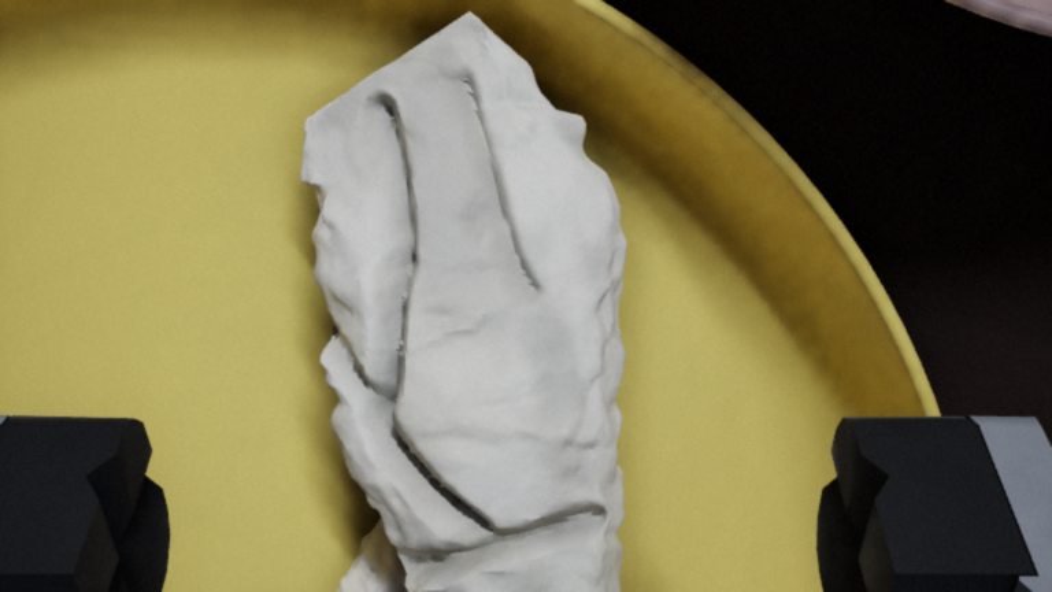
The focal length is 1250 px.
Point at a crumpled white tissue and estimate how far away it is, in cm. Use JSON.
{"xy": [519, 426], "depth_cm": 13.7}
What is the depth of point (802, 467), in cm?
16.6
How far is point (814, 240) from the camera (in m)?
0.15
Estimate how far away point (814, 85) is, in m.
0.16
